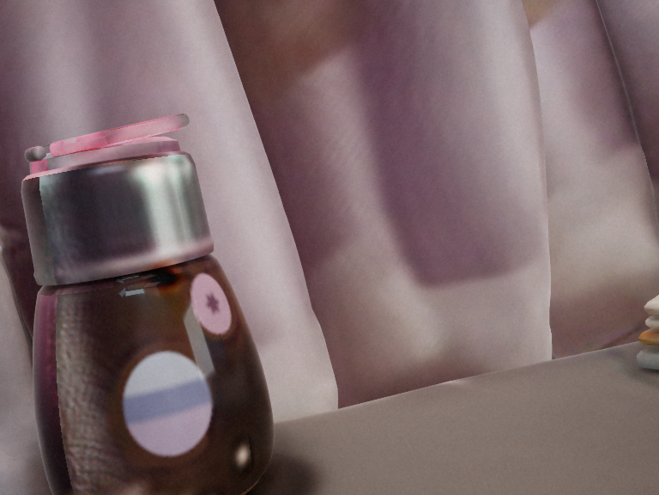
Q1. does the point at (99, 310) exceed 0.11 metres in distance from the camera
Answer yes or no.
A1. yes

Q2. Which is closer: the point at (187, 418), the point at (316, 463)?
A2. the point at (187, 418)

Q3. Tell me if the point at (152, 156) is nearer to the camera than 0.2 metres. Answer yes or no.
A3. no

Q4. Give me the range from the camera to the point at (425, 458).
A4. approx. 0.286 metres

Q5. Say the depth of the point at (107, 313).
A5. approx. 0.248 metres

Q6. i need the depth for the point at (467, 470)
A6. approx. 0.270 metres

